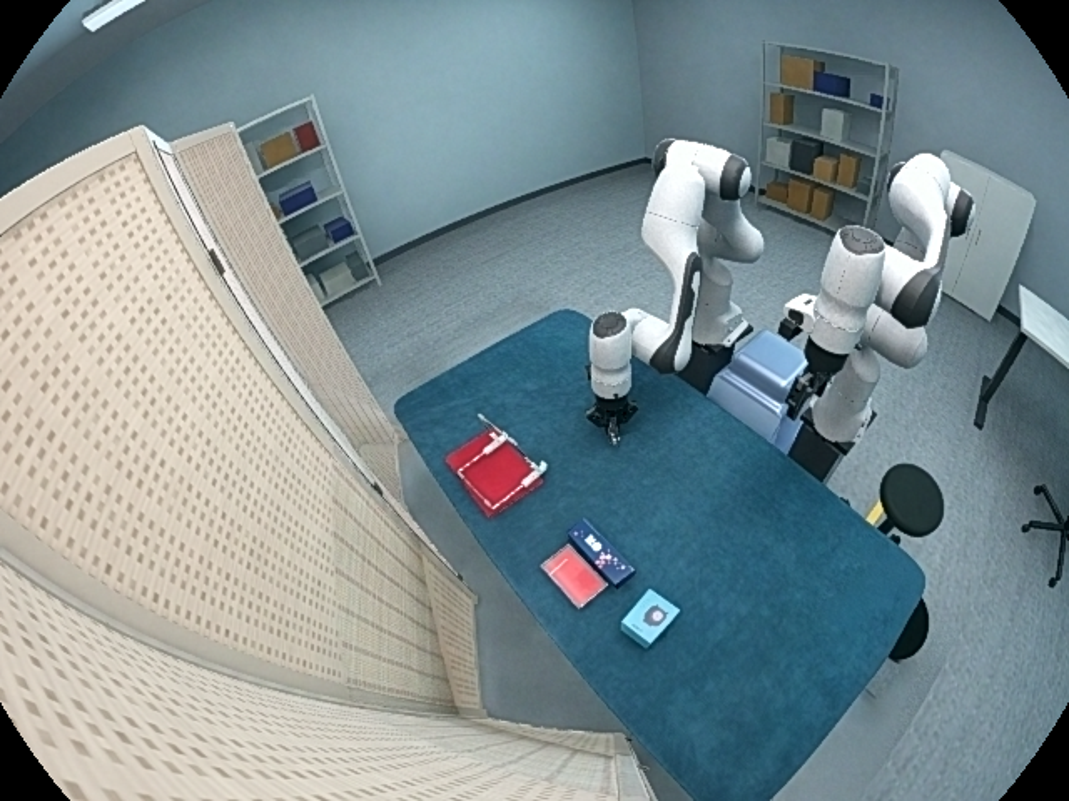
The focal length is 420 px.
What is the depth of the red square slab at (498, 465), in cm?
104.7
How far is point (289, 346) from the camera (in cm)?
114.4
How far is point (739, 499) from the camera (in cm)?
88.0
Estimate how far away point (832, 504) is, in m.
0.812
